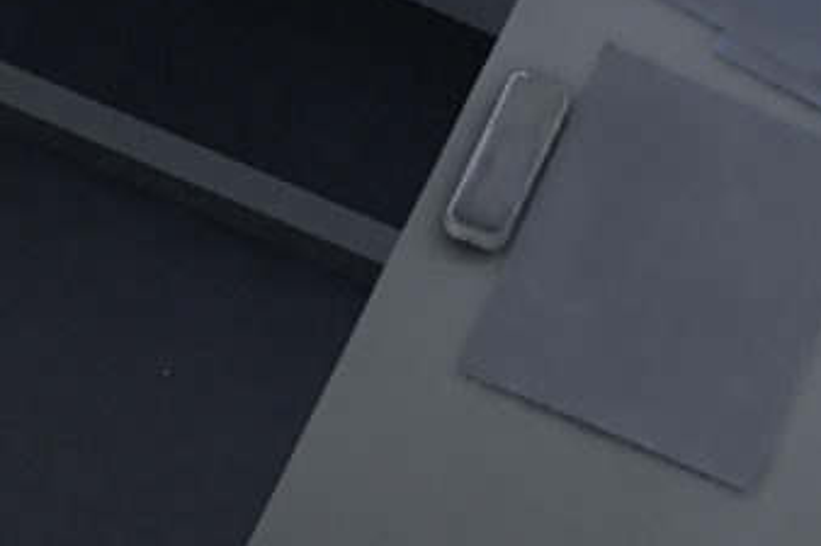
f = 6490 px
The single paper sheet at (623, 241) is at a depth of 4.33 m.
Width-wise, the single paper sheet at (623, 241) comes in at 0.21 m.
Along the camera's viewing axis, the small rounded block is 4.36 m out.
